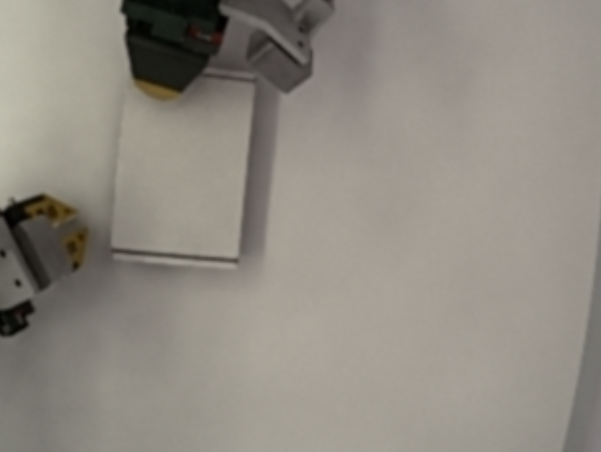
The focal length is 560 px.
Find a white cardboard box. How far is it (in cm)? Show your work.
Position in the image: (190, 192)
Edge pixels: (117, 159), (246, 171)
Span in pixels = sqrt((246 - 117)**2 + (171 - 159)**2) = 130 px
Physical span ~ 10.0 cm
Depth = focal length * physical span / span in pixels = 560 * 10.0 / 130 = 43.1 cm
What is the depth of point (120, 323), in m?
0.449
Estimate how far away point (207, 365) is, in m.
0.468
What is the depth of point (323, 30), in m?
0.492
